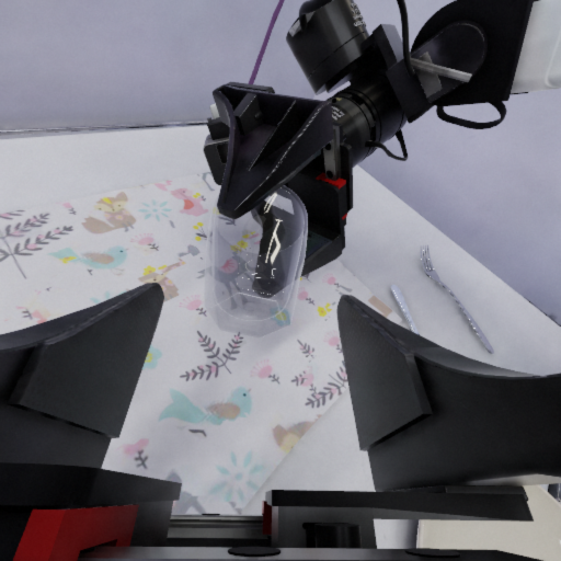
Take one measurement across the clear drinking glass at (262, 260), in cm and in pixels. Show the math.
Real span ≈ 5.3 cm
Edges: (206, 254), (303, 265)
Apparent span = √((303 − 206)² + (265 − 254)²) = 98 px
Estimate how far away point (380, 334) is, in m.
0.099
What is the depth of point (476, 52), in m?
0.181
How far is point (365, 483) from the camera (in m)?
0.263
